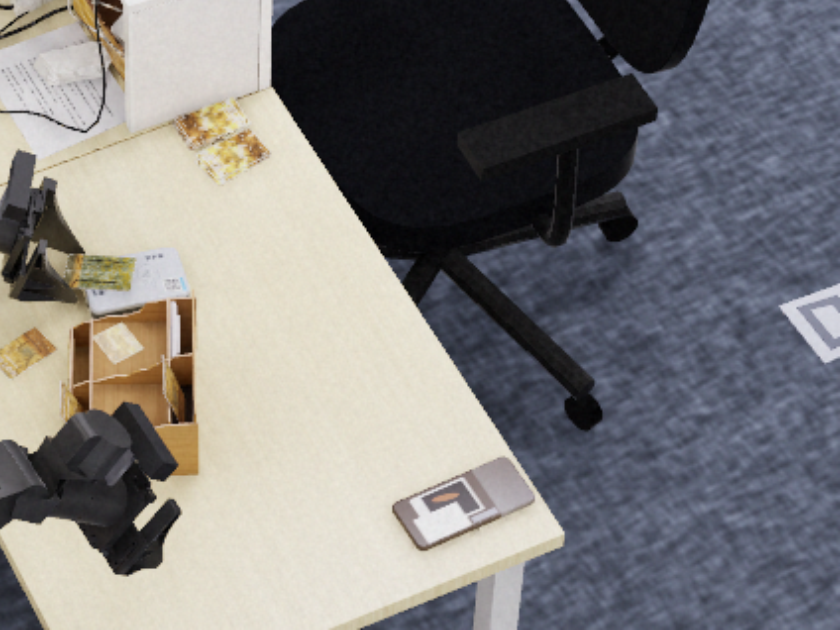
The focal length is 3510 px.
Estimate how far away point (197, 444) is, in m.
4.121
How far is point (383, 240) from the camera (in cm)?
481.1
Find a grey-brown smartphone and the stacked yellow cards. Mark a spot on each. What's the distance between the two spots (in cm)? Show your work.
Grey-brown smartphone: at (430, 506), depth ~ 412.1 cm
Stacked yellow cards: at (246, 149), depth ~ 451.6 cm
Offset across the image ~ 45.4 cm
Depth offset = 451.6 - 412.1 = 39.5 cm
Total distance = sqrt(offset across the image**2 + depth offset**2) = sqrt(45.4**2 + 39.5**2) = 60.2 cm
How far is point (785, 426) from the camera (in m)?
5.133
